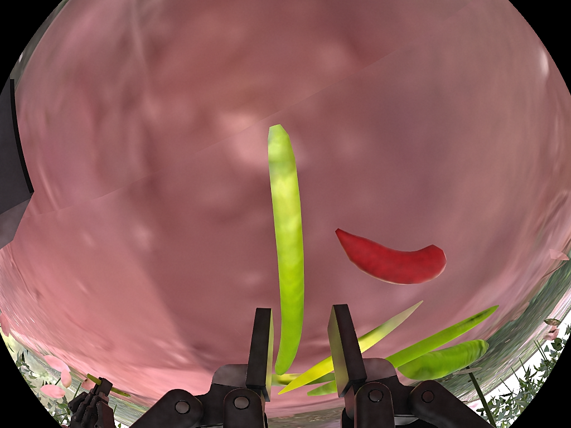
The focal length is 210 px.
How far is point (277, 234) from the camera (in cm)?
8.2
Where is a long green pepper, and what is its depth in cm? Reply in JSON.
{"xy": [279, 141], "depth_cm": 6.8}
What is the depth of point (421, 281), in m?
0.08
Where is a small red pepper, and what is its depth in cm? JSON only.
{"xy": [430, 268], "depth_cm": 8.2}
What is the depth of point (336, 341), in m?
0.07
